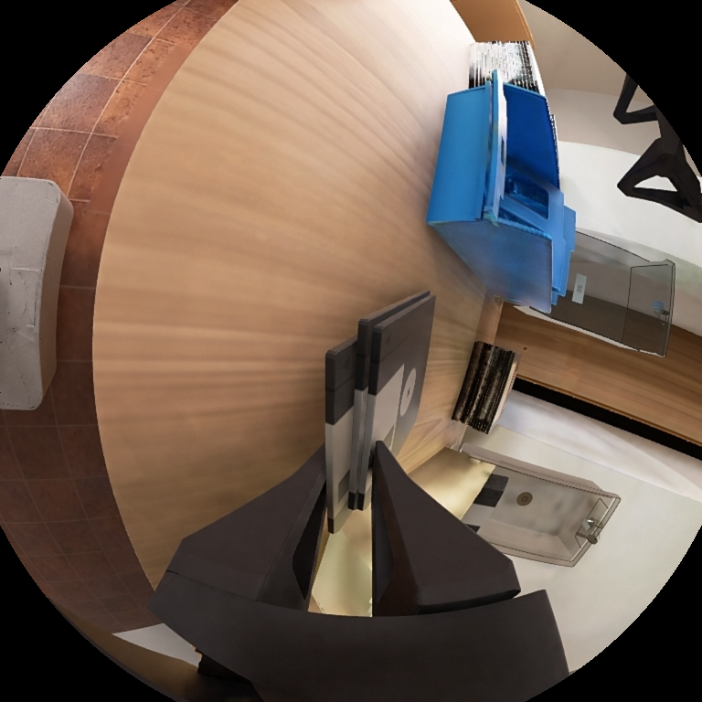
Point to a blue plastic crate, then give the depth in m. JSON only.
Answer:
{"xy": [483, 204], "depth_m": 0.110}

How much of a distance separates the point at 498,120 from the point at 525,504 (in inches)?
17.07

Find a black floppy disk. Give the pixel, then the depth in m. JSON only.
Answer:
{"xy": [338, 377], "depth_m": 0.075}

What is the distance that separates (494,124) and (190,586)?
0.645 feet

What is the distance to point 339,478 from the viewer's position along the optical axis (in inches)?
3.65

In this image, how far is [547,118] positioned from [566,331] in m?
0.569

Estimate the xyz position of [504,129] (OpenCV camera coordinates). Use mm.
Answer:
(86, -124, 97)

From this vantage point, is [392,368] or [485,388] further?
[485,388]

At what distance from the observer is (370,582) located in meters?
0.121

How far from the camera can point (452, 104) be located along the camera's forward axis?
0.393 ft

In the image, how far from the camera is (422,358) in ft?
0.516

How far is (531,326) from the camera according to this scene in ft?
1.868

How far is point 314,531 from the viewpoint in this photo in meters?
0.081

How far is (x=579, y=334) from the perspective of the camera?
0.482 m

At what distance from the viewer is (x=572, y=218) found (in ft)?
0.612

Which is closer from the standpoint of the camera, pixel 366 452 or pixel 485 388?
pixel 366 452

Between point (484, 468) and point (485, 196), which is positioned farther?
point (484, 468)

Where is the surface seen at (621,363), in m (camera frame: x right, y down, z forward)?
(0.639, 0.029, 0.409)

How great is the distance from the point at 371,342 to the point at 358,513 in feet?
0.489
